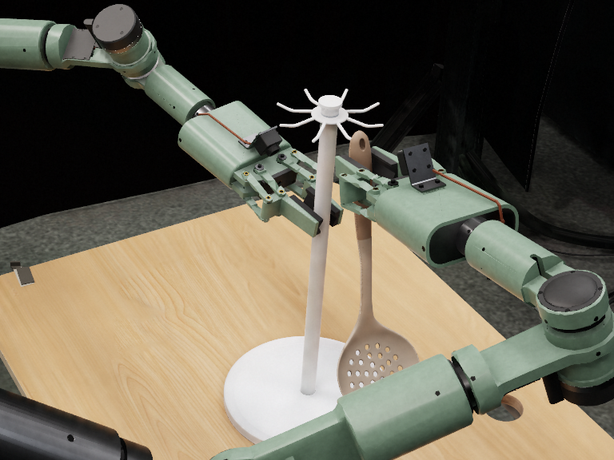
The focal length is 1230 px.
What is the depth value of the brown slotted skimmer spoon located at (x=366, y=335)?
A) 0.85 m
B) 2.13 m
C) 0.54 m
D) 1.35 m

D

Which one's further back, the surface at (x=282, y=232) or the surface at (x=240, y=130)?
A) the surface at (x=282, y=232)
B) the surface at (x=240, y=130)

A

Give the 3D distance separating the white utensil stand located at (x=256, y=390) and the brown slotted skimmer spoon located at (x=366, y=335).
A) 0.23 m
B) 0.13 m
C) 0.44 m

A

Give the depth of the surface at (x=428, y=298) relative to the camera.
A) 1.71 m
B) 1.07 m

A

Which is further into the scene, the surface at (x=384, y=258) or the surface at (x=284, y=211)?
A) the surface at (x=384, y=258)
B) the surface at (x=284, y=211)

A

Which is farther out, the surface at (x=472, y=214) or the white utensil stand located at (x=256, y=390)?
A) the surface at (x=472, y=214)
B) the white utensil stand located at (x=256, y=390)

B

Estimate the camera's range to the surface at (x=197, y=446).
A) 1.46 m
B) 2.13 m

A

Quick check: how far is the surface at (x=240, y=130) from the surface at (x=197, y=446)?
A) 0.38 m
B) 0.76 m

A

